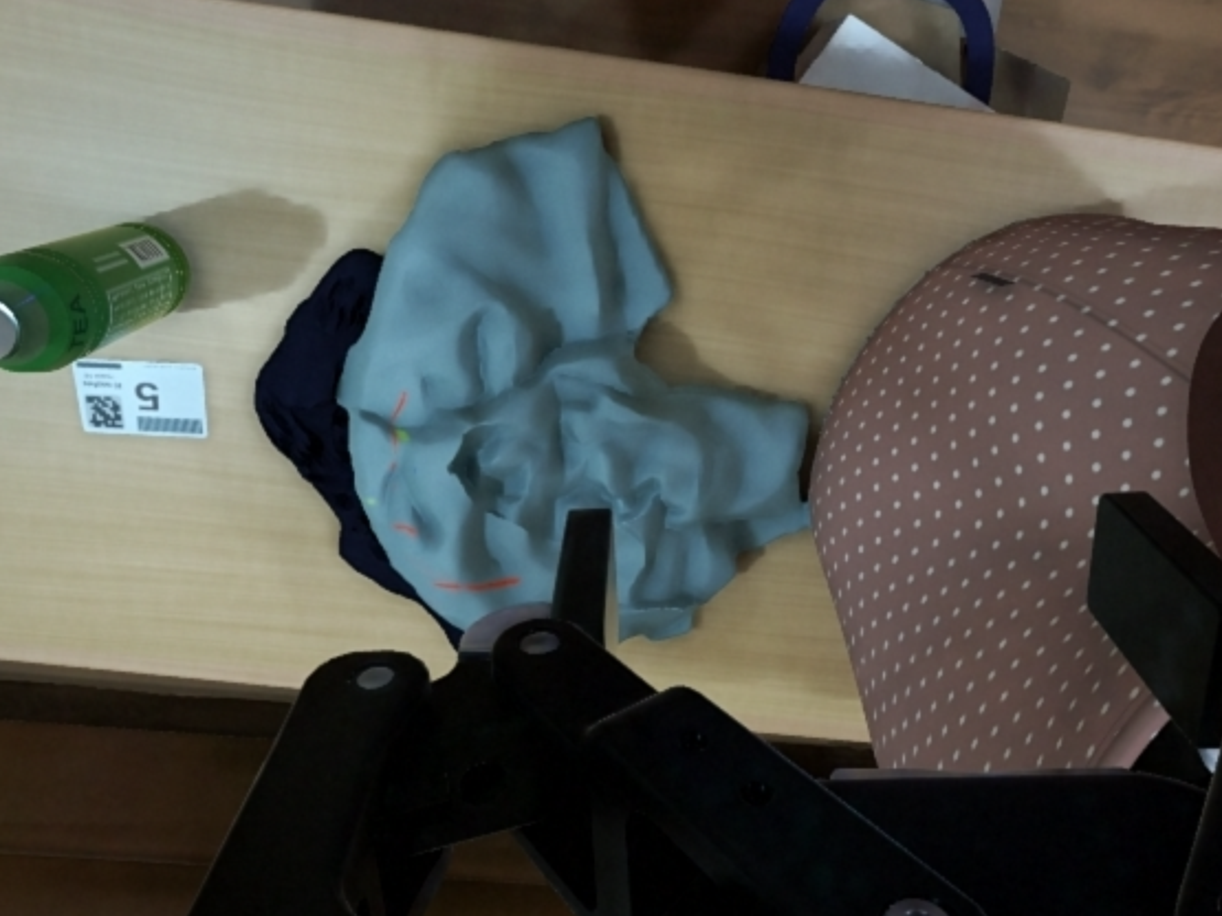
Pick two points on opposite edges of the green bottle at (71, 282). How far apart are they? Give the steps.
Real span ≈ 6.3 cm
Endpoints: (52, 242), (104, 347)
Apparent span = √((104 − 52)² + (347 − 242)²) = 117 px
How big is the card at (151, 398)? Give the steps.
Real span ≈ 8.7 cm
Endpoints: (77, 394), (204, 401)
Apparent span = √((204 − 77)² + (401 − 394)²) = 127 px
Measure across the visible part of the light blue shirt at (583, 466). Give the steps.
Real span ≈ 32.3 cm
Endpoints: (405, 220), (693, 618)
Apparent span = √((693 − 405)² + (618 − 220)²) = 491 px
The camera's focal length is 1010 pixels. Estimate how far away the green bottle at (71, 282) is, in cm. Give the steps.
Distance from the camera = focal length × real span ÷ apparent span = 1010 × 6.3 ÷ 117 = 54.4 cm
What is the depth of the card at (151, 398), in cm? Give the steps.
Distance from the camera = focal length × real span ÷ apparent span = 1010 × 8.7 ÷ 127 = 69.2 cm
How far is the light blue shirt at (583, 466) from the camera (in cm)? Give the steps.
Distance from the camera = focal length × real span ÷ apparent span = 1010 × 32.3 ÷ 491 = 66.4 cm
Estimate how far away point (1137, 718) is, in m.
0.334
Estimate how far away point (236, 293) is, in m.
0.688
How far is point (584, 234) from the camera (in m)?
0.650
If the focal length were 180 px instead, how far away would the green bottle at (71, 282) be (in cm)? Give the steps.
Distance from the camera = focal length × real span ÷ apparent span = 180 × 6.3 ÷ 117 = 9.7 cm
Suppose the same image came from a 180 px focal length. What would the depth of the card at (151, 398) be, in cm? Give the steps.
Distance from the camera = focal length × real span ÷ apparent span = 180 × 8.7 ÷ 127 = 12.3 cm
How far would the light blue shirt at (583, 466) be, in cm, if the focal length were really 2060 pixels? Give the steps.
Distance from the camera = focal length × real span ÷ apparent span = 2060 × 32.3 ÷ 491 = 135.5 cm
